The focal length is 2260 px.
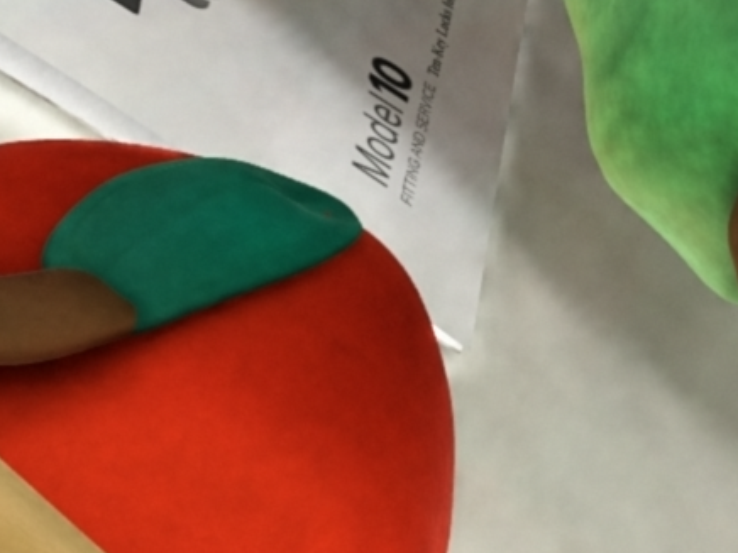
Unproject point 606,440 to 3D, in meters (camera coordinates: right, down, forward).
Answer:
(0.041, 0.028, 0.390)

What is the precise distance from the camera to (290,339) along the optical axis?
0.24 meters

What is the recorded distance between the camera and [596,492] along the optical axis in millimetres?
379

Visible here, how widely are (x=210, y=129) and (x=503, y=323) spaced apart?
0.209 ft

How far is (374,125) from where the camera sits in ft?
1.32

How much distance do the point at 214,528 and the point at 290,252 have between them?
0.03 meters

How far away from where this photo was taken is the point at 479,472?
0.36 metres

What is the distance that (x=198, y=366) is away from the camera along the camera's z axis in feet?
0.76

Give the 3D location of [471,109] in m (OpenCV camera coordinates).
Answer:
(0.019, -0.032, 0.428)

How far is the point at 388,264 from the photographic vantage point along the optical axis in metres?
0.26

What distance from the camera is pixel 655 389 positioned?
0.41 m

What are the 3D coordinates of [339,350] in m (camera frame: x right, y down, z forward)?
(-0.003, 0.008, 0.238)

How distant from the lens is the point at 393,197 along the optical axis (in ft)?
1.29

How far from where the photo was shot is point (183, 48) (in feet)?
1.26
